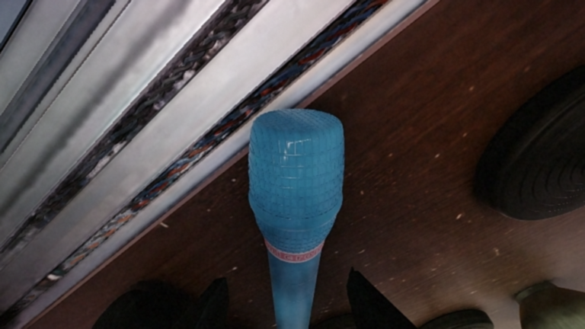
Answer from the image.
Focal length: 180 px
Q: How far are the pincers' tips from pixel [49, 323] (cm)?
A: The Euclidean distance from the gripper fingertips to pixel [49, 323] is 24.7 cm.
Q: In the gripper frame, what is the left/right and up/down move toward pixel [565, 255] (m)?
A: The sideways and vertical offset from the gripper's axis to pixel [565, 255] is 0.317 m to the right and 0.080 m down.
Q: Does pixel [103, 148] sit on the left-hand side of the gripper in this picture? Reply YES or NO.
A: YES.
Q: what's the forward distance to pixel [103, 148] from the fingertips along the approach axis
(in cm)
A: Only counting the approach direction, pixel [103, 148] is forward of the fingertip plane by 3.3 cm.
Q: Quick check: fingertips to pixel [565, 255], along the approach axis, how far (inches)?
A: The forward distance from the fingertips along the approach axis to pixel [565, 255] is 3.0 in.
